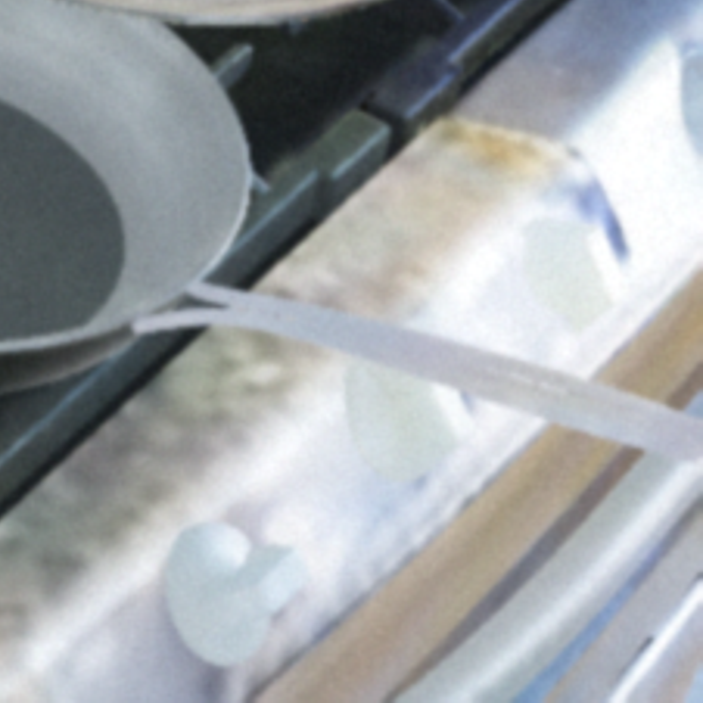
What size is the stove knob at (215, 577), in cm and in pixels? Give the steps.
Actual span ≈ 4.4 cm
Edge pixels: (172, 544), (270, 619)
Span in the image = √((270 - 172)² + (619 - 544)²) = 123 px
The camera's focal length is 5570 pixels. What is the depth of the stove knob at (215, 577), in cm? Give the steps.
Distance from the camera = focal length · actual span / span in the image = 5570 · 4.4 / 123 = 199.3 cm
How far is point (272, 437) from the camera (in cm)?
198.2
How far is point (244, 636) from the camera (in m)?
1.932
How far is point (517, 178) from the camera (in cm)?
212.4
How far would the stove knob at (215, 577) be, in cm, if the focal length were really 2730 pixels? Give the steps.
Distance from the camera = focal length · actual span / span in the image = 2730 · 4.4 / 123 = 97.7 cm
